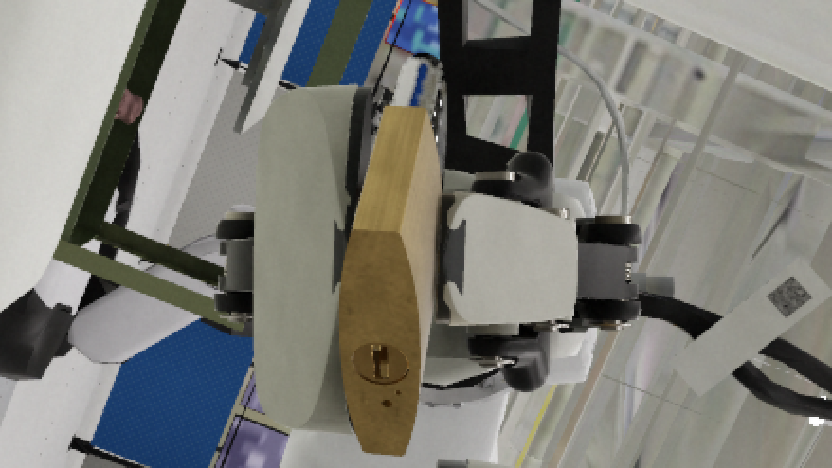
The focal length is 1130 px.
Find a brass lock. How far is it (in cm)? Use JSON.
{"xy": [393, 258], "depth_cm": 15.3}
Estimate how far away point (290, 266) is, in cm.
20.1
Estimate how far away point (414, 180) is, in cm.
16.1
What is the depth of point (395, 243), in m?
0.15
